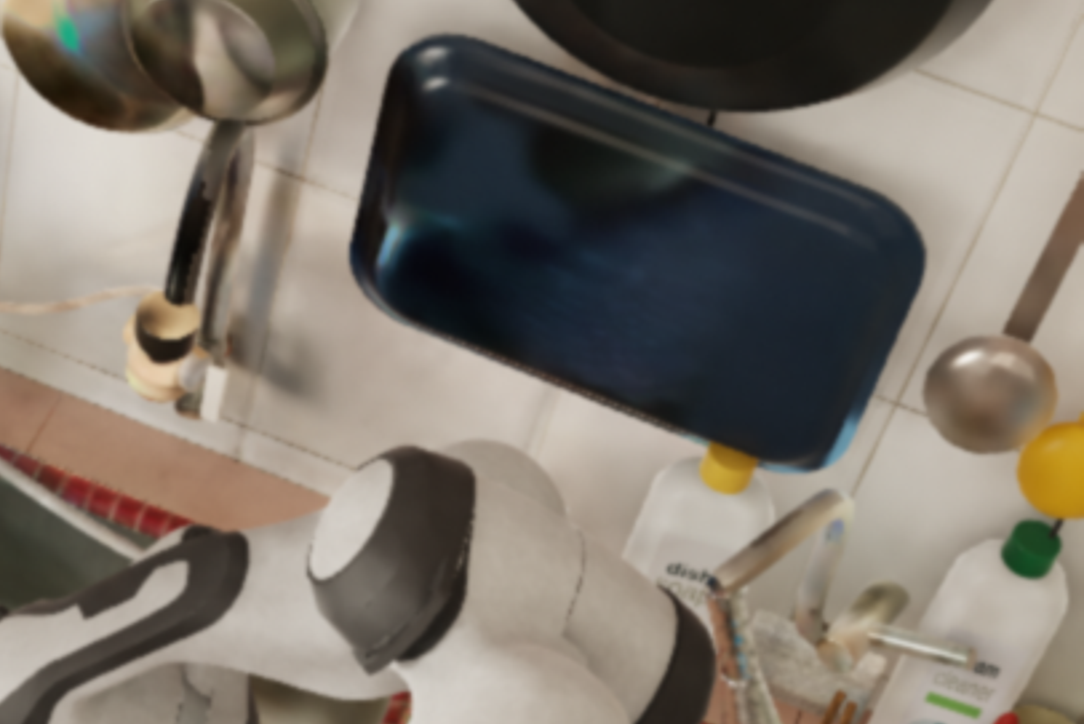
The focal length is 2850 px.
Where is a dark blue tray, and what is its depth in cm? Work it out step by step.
Location: (495, 263)
Endpoints: (368, 156), (888, 356)
Apparent size = sqrt((888 - 368)^2 + (356 - 156)^2) = 557 px
Actual size: about 34.1 cm
Distance from the camera = focal length * actual size / apparent size = 2850 * 34.1 / 557 = 174.5 cm
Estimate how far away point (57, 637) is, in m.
1.660
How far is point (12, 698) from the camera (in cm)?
167.3
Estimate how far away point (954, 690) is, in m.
1.885
